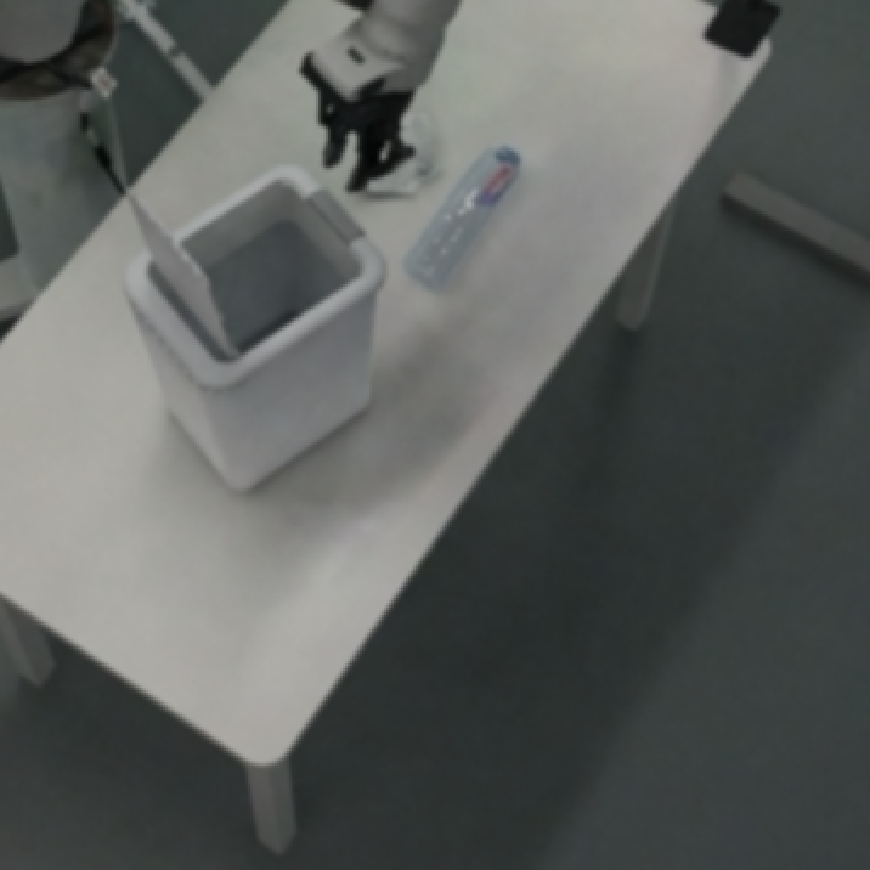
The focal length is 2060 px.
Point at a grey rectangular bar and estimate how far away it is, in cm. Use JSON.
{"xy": [766, 205], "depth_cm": 348.7}
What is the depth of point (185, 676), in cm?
235.5
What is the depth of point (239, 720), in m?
2.329
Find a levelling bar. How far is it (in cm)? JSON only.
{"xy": [137, 13], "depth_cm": 361.8}
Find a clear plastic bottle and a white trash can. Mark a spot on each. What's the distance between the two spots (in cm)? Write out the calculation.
Clear plastic bottle: pixel (443, 239), depth ≈ 258.8 cm
White trash can: pixel (268, 268), depth ≈ 247.1 cm
Difference across the image ≈ 21.8 cm
Depth difference = 258.8 − 247.1 = 11.7 cm
Distance = √(difference across the image² + depth difference²) = √(21.8² + 11.7²) = 24.7 cm
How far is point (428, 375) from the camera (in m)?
2.546
